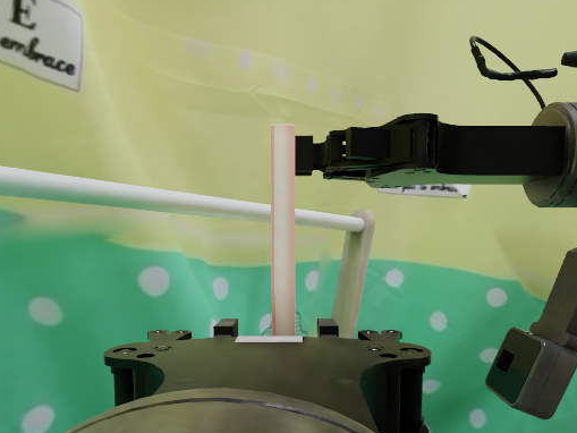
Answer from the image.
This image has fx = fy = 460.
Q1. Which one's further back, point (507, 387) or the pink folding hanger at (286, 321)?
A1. point (507, 387)

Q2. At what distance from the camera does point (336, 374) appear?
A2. 4.0 in

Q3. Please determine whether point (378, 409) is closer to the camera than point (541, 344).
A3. yes

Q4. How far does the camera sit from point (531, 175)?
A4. 9.6 in

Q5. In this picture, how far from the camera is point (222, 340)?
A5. 5.4 in

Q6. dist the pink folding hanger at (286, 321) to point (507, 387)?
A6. 5.8 in

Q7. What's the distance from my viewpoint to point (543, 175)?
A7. 9.6 in

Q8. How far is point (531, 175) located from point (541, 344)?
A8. 3.6 in

